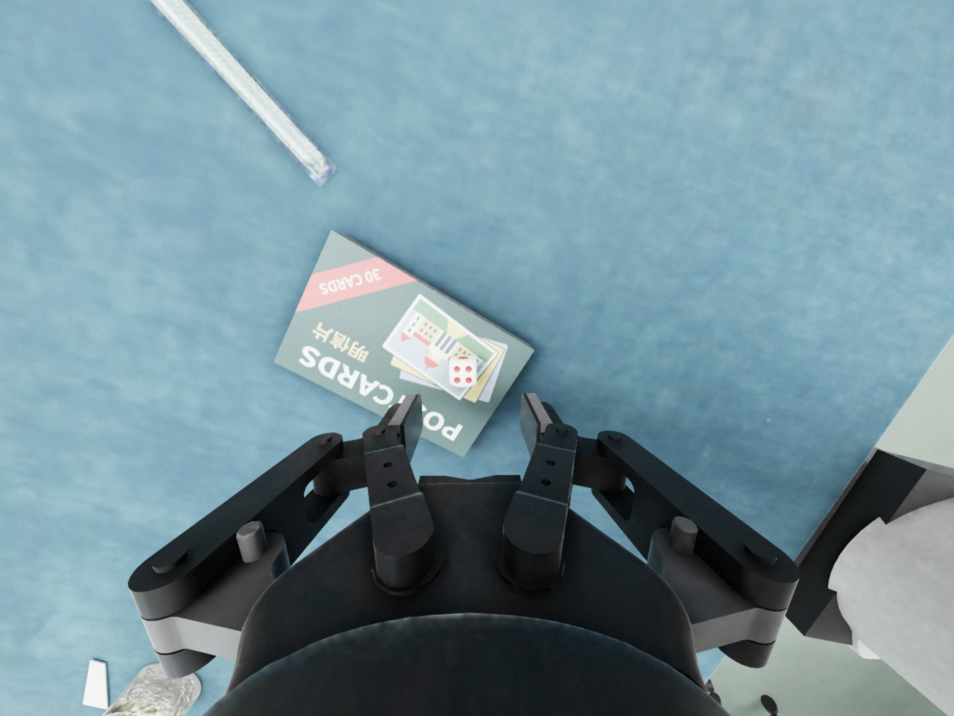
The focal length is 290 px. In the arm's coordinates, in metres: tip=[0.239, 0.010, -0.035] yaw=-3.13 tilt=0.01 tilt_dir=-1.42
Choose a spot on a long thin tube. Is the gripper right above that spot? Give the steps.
Long thin tube: pixel (180, 20)
Going straight down, the gripper lands at: (471, 385)
Gap right in the picture ≈ -0.156 m
Gap up in the picture ≈ 0.203 m
Picture right, in the arm's axes = (cos(yaw), sin(yaw)) = (cos(-3.13), sin(-3.13)) = (-1.000, -0.012)
Picture up, in the arm's axes = (-sin(yaw), cos(yaw)) = (0.012, -1.000)
Move = gap right × picture right + gap up × picture up = -0.156 × (-1.000, -0.012) + 0.203 × (0.012, -1.000) = (0.158, -0.201) m
Goal = tip + move = (0.239, 0.010) + (0.158, -0.201) = (0.397, -0.191) m
Length of the move = √(0.158² + (-0.201)²) = 0.256 m
Lined up (within 0.02 m)? 0.256 ≥ 0.02, so no
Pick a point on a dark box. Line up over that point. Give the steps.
Dark box: pixel (405, 344)
Going straight down, the gripper lands at: (471, 385)
Gap right in the picture ≈ -0.044 m
Gap up in the picture ≈ 0.029 m
Picture right, in the arm's axes = (cos(yaw), sin(yaw)) = (cos(-3.13), sin(-3.13)) = (-1.000, -0.012)
Picture up, in the arm's axes = (-sin(yaw), cos(yaw)) = (0.012, -1.000)
Move = gap right × picture right + gap up × picture up = -0.044 × (-1.000, -0.012) + 0.029 × (0.012, -1.000) = (0.044, -0.028) m
Goal = tip + move = (0.239, 0.010) + (0.044, -0.028) = (0.283, -0.018) m
Length of the move = √(0.044² + (-0.028)²) = 0.052 m
Lined up to begin with (within 0.02 m)? 0.052 ≥ 0.02, so no
